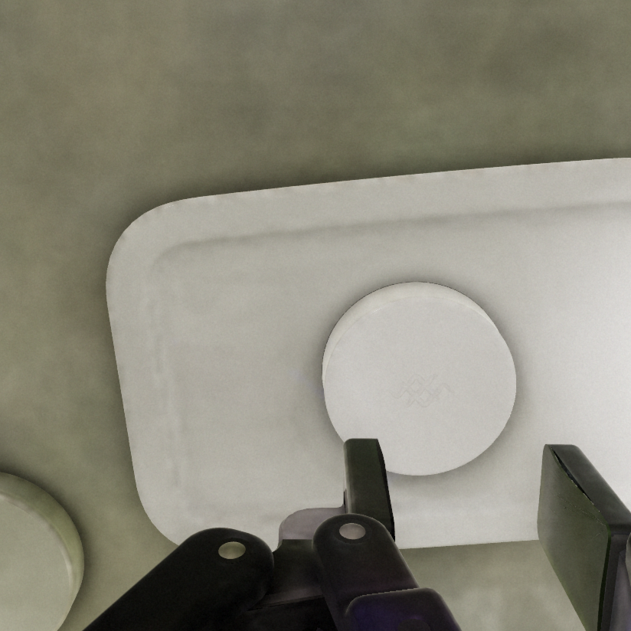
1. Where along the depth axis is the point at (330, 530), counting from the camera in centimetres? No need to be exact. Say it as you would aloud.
Twelve centimetres.
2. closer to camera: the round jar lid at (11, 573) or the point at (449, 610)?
The point at (449, 610).
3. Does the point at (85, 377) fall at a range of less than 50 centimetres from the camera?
Yes.
